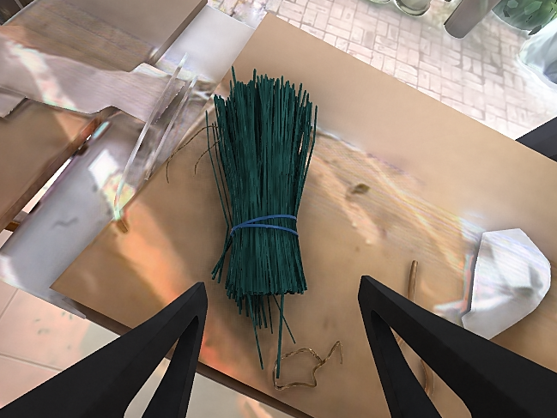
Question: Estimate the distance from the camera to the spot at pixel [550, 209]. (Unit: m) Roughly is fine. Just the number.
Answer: 0.24

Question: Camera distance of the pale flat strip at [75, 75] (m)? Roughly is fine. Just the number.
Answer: 0.19

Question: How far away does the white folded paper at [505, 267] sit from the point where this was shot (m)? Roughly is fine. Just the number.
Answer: 0.19

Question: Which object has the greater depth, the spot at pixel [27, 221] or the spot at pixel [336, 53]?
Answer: spot at pixel [336, 53]

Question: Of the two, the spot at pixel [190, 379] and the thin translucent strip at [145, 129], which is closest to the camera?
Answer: spot at pixel [190, 379]

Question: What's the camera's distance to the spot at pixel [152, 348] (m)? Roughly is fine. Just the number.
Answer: 0.06

